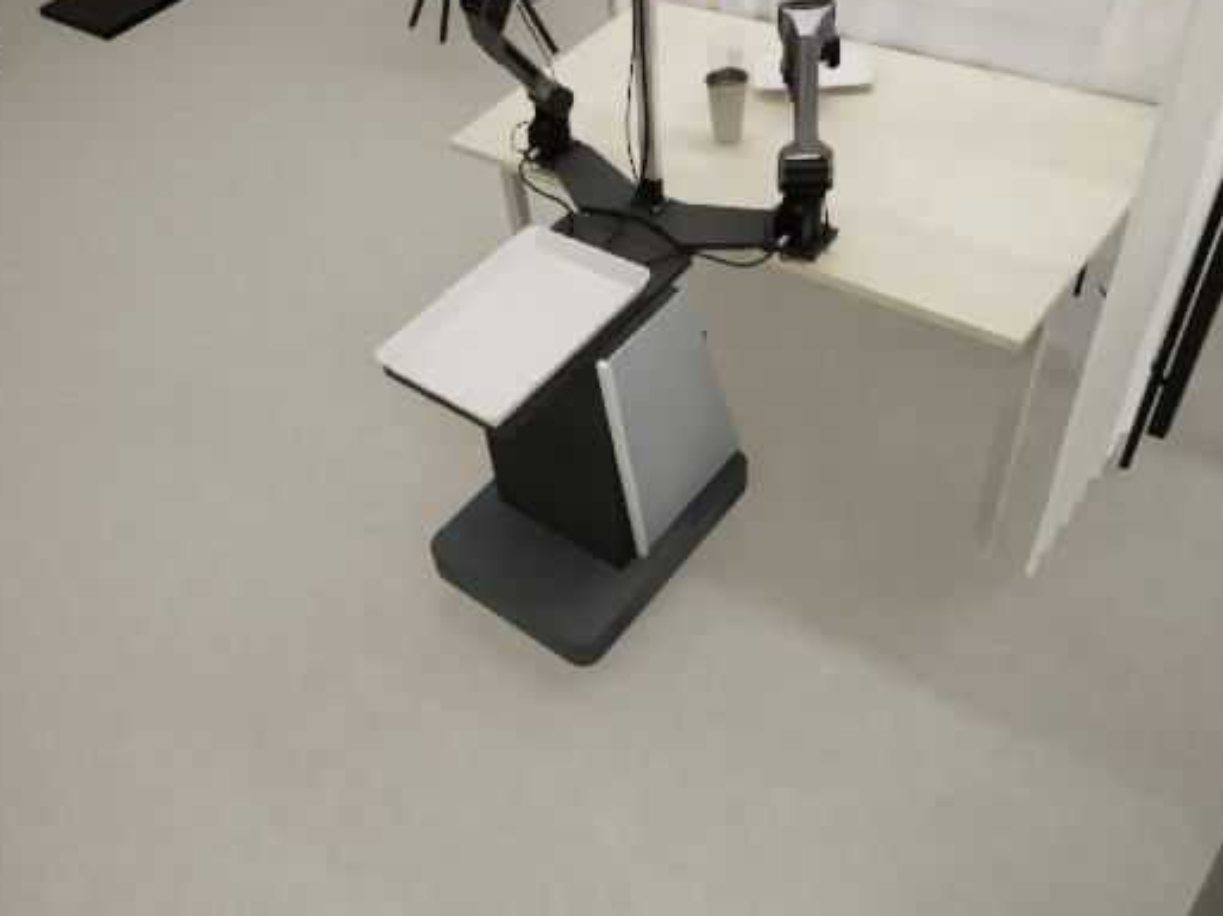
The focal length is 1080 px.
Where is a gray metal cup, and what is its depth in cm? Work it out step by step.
Location: (726, 124)
Edges: (726, 67), (726, 147)
Size in pixels = 147 - 67 = 80 px
Real size ≈ 16.5 cm
Distance from the camera = focal length * real size / size in pixels = 1080 * 16.5 / 80 = 222.8 cm
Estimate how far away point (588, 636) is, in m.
2.275
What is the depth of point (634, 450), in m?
2.143
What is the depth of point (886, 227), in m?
2.069
